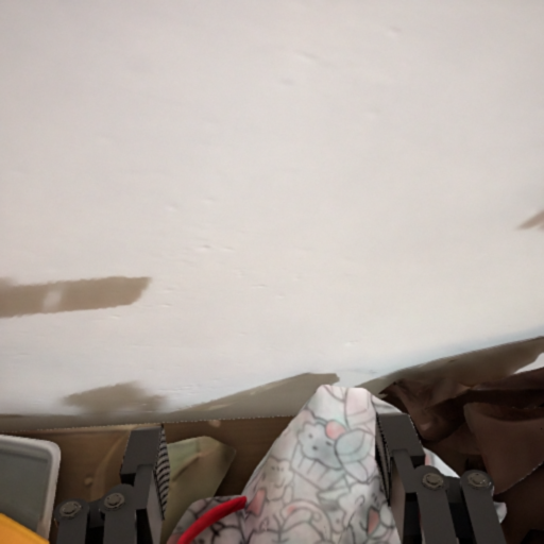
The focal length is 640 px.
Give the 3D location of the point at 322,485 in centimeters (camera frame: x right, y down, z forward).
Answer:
(2.7, 11.5, 34.3)

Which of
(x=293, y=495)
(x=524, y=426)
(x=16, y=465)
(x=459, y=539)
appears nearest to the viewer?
(x=459, y=539)

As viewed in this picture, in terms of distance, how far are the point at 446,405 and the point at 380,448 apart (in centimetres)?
27.0

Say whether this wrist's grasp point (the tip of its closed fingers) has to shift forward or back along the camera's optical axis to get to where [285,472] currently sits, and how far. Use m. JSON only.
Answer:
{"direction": "forward", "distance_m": 0.170}

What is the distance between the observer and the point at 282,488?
0.34 m

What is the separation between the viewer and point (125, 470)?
0.510 feet

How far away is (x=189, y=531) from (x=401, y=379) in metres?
0.17

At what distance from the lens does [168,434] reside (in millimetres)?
381

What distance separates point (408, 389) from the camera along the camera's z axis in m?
0.42

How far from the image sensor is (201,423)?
0.40 m

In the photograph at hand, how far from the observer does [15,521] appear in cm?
30.2

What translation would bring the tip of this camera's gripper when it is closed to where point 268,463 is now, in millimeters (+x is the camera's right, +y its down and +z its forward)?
(-2, 60, 174)

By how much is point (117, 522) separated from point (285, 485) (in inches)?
8.44

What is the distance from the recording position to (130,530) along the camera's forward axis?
0.14 metres

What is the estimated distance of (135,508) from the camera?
14.4cm

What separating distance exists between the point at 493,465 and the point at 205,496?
165mm

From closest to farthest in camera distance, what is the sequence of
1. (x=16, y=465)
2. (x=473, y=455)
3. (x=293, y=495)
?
(x=16, y=465) → (x=293, y=495) → (x=473, y=455)

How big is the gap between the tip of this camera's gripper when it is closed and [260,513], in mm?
176

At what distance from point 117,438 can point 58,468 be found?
0.04m

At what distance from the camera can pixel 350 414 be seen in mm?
367

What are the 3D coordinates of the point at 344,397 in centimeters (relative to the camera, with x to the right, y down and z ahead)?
(4.2, 7.3, 37.0)

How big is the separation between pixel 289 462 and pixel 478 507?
8.60 inches

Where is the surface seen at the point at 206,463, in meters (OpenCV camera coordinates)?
(-0.038, 0.112, 0.371)

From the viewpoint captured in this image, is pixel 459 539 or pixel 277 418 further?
pixel 277 418

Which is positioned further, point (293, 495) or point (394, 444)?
point (293, 495)

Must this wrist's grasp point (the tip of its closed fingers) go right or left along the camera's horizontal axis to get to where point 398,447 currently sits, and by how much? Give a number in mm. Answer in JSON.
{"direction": "right", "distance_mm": 32}

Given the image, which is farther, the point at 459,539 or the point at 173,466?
the point at 173,466
